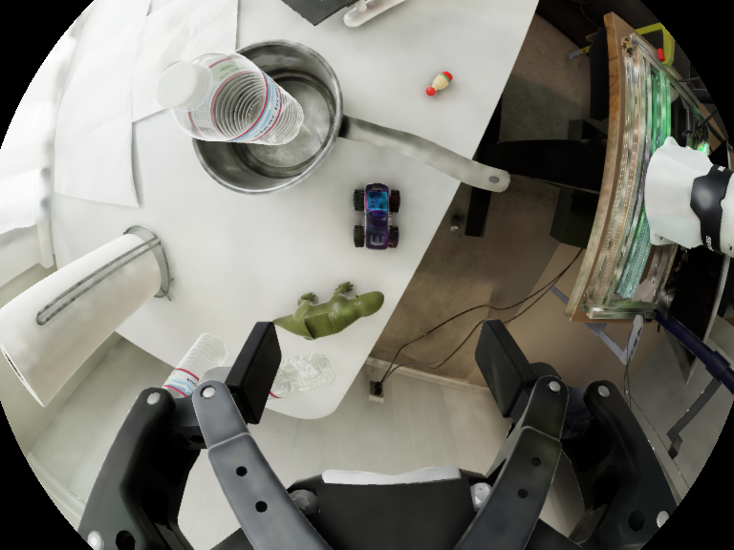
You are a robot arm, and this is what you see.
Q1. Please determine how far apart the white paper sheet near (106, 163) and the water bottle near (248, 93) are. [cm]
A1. Somewhere around 39.0 centimetres.

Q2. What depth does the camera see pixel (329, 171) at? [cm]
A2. Looks like 29.6 centimetres.

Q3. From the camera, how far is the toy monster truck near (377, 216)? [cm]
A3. Estimated at 27.0 centimetres.

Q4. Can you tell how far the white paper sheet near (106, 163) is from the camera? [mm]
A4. The depth is 259 millimetres.

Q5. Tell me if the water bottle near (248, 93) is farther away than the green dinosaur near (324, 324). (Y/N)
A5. N

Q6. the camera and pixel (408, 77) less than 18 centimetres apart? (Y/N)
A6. N

